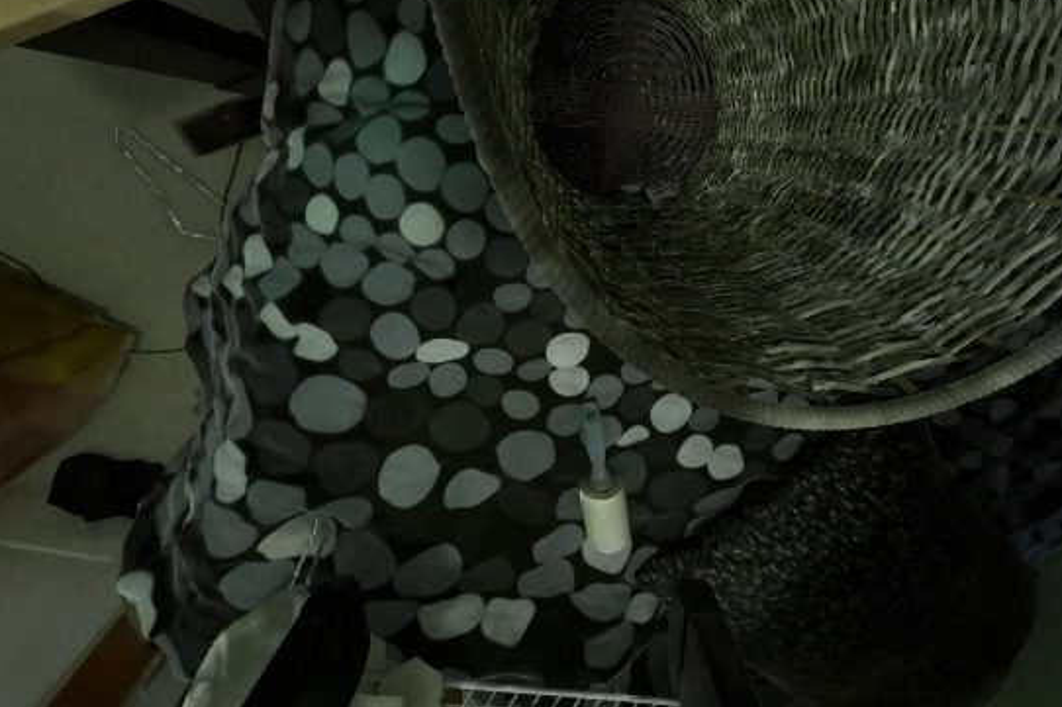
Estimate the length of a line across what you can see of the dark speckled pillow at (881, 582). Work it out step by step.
True span ≈ 39.1 cm
Edge pixels: (760, 673), (981, 508)
Span in pixels = √((981 − 760)² + (673 − 508)²) = 276 px
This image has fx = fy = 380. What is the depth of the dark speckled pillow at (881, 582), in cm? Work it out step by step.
Depth = focal length × true span ÷ span in pixels = 380 × 39.1 ÷ 276 = 53.8 cm
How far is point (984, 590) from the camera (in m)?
0.540
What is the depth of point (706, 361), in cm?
14.2
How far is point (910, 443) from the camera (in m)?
0.493
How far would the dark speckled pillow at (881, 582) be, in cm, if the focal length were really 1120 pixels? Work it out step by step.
Depth = focal length × true span ÷ span in pixels = 1120 × 39.1 ÷ 276 = 158.7 cm
